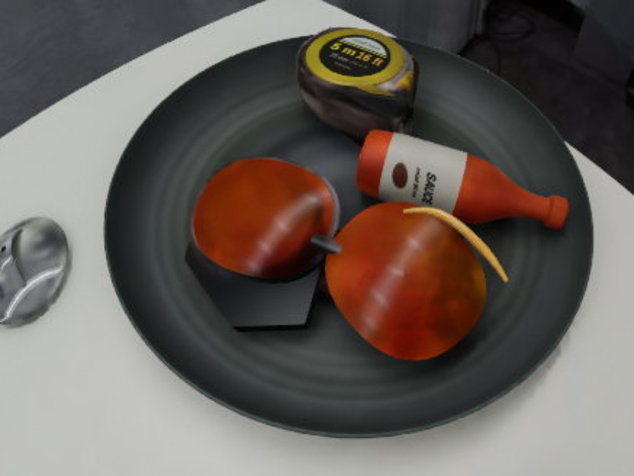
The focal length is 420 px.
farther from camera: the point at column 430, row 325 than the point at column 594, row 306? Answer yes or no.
no
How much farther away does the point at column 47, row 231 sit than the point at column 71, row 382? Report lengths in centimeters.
4.2 cm
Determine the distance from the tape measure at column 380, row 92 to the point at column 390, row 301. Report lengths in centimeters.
11.3 cm
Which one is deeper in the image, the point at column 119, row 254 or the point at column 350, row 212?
the point at column 350, row 212
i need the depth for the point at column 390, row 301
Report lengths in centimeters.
16.3 cm
